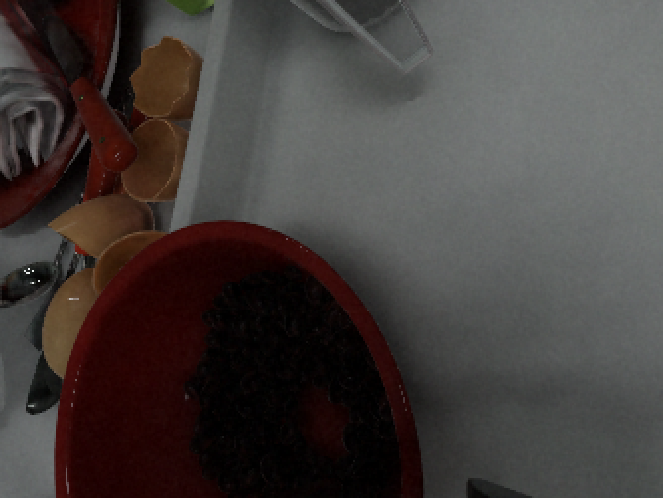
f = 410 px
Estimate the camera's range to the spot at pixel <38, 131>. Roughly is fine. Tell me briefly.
Depth: 31 cm.
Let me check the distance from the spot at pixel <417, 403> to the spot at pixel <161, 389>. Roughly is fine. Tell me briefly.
Around 12 cm.
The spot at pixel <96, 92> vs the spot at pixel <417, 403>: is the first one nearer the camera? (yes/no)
no
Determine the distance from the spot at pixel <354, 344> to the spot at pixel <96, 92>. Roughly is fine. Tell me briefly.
~21 cm
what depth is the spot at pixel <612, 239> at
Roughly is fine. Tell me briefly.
Roughly 13 cm.
